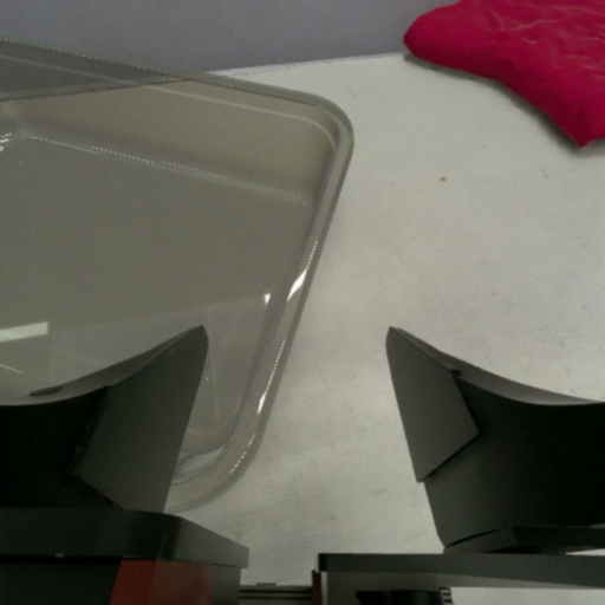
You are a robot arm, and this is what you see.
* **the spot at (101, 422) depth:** 8 centimeters
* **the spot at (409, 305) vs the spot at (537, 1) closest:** the spot at (409, 305)
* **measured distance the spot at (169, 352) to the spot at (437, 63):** 50 centimeters
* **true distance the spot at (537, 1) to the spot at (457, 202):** 32 centimeters
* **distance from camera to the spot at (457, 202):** 35 centimeters
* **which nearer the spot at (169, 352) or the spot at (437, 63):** the spot at (169, 352)
